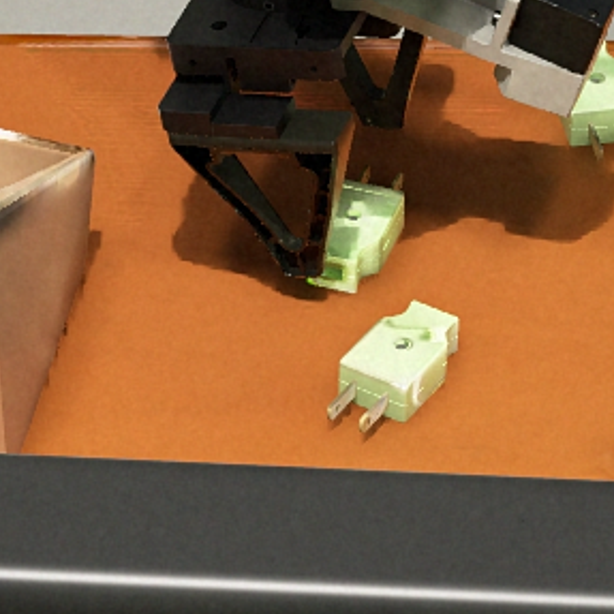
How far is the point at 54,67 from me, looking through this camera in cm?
169 cm
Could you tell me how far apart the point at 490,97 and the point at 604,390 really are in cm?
17 cm
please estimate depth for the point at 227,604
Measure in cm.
65 cm
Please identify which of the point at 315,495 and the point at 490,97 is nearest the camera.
the point at 315,495
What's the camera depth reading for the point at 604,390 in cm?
155 cm
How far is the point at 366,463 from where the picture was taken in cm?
152 cm
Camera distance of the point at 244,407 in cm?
154 cm
